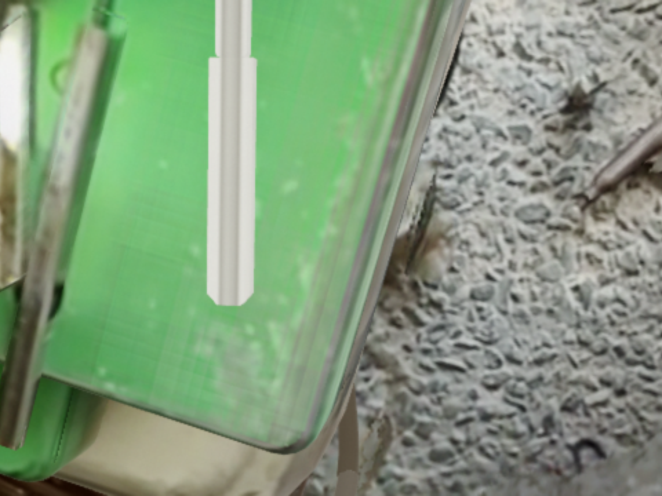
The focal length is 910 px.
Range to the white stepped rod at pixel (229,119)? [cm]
15.4 cm from the camera.

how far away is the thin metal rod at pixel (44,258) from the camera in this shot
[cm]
It's roughly 16.1 cm from the lens.

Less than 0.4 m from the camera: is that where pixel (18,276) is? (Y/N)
Y

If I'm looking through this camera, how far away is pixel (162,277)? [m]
0.161 m or so.

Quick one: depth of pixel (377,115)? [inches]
Around 6.0 in.

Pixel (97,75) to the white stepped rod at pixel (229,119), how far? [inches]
Straight line: 1.0 in.

